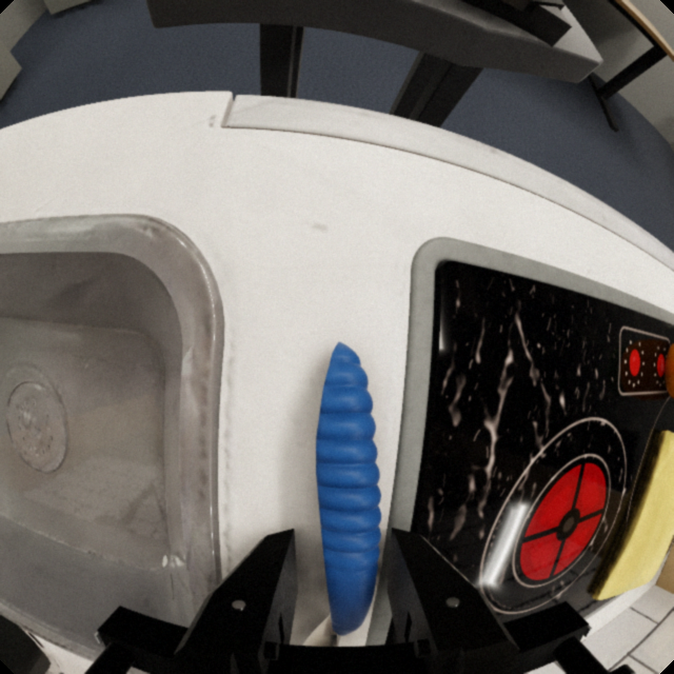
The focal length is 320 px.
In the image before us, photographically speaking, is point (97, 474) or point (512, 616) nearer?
point (512, 616)

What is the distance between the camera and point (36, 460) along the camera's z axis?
11.0cm

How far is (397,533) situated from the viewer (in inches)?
3.00

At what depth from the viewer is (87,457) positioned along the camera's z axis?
118mm

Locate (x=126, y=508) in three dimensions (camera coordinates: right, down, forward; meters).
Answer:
(-0.104, 0.085, 0.120)

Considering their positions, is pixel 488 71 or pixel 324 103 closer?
pixel 324 103

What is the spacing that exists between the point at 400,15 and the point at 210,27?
1.58 metres

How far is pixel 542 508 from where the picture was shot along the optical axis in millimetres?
93

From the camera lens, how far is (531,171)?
4.22 inches

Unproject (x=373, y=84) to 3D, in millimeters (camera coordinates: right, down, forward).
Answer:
(141, -978, 974)

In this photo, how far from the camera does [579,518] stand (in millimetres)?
97

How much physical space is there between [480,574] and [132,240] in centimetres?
16.1

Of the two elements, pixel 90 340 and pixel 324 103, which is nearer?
pixel 324 103

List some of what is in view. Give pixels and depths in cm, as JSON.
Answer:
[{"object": "yellow cloth", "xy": [650, 510], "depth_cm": 10.1}, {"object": "spoon", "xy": [355, 432], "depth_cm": 6.7}]

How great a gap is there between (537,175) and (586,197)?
3.6 cm

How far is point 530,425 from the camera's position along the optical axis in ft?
0.31

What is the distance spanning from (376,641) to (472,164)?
184 millimetres

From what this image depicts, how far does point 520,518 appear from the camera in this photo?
9.1cm
